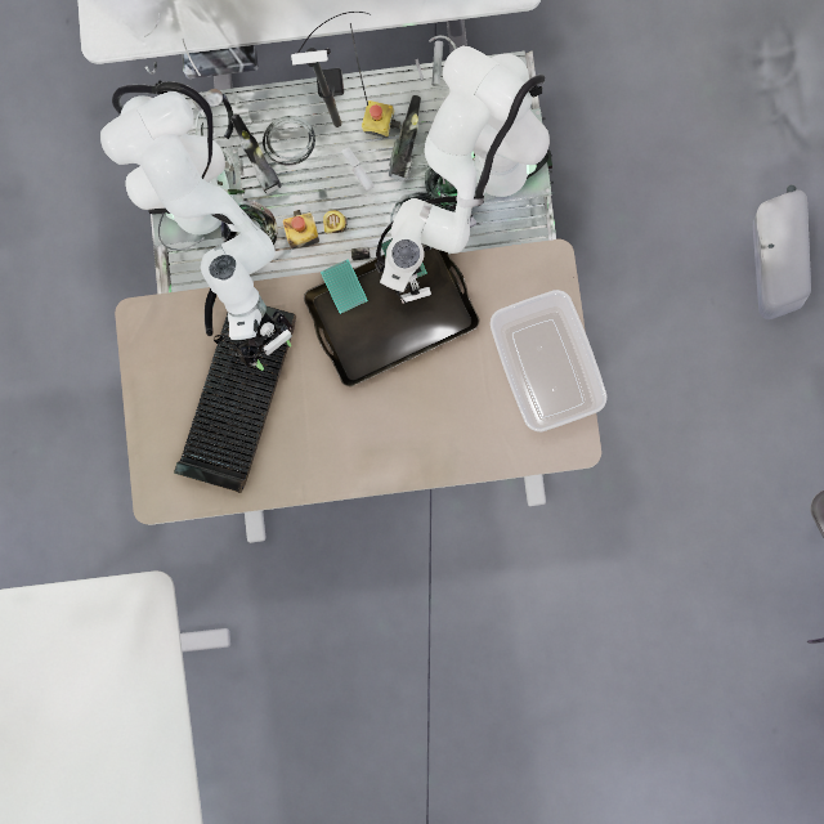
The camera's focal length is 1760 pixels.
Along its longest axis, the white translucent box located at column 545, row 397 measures 0.3 m.
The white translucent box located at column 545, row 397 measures 0.2 m across.
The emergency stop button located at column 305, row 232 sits 4.7 m from the camera.
